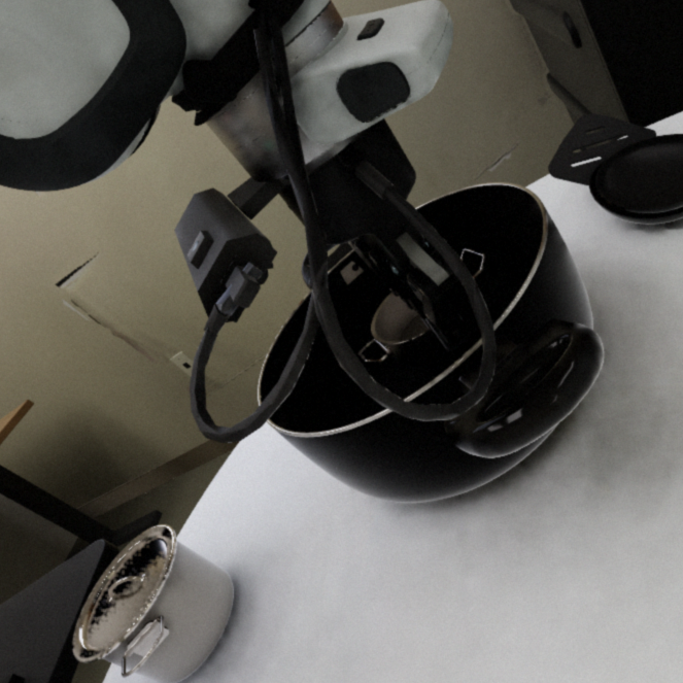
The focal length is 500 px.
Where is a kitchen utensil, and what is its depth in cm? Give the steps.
Location: (582, 177)
Edges: (551, 175), (624, 121)
Size in the image = sqrt((624 - 551)^2 + (175 - 121)^2) = 91 px
True size ≈ 9.0 cm
Depth = focal length * true size / size in the image = 500 * 9.0 / 91 = 49.5 cm
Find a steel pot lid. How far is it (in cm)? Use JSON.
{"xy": [145, 570], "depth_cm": 37.1}
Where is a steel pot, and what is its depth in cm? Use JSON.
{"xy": [176, 633], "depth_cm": 35.0}
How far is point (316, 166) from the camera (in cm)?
26.5
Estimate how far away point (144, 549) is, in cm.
39.4
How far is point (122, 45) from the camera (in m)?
0.193
